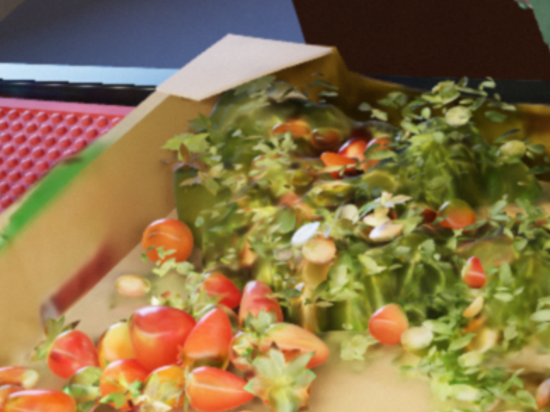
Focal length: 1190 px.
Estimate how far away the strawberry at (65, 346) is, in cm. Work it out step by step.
Physical span ≈ 2.8 cm
Edges: (46, 338), (99, 361)
Span in pixels = √((99 - 46)² + (361 - 338)²) = 58 px
Distance from the camera = focal length × physical span / span in pixels = 1190 × 2.8 / 58 = 57.4 cm
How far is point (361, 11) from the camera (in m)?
2.191
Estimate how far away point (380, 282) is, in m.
0.553
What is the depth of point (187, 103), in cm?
65.6
